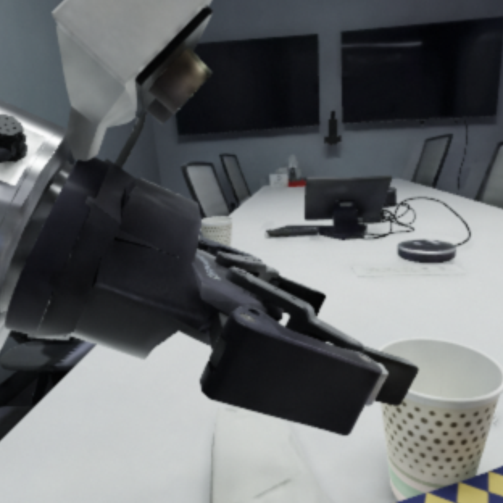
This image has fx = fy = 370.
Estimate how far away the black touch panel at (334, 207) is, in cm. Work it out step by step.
True size ≈ 26.2 cm
Endpoints: (305, 207), (383, 207)
Size in the image = 383 - 305 = 78 px
Depth = focal length · true size / size in the image = 370 · 26.2 / 78 = 124.3 cm
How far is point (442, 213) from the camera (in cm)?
149.4
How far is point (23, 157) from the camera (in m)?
0.112
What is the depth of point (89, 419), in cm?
40.6
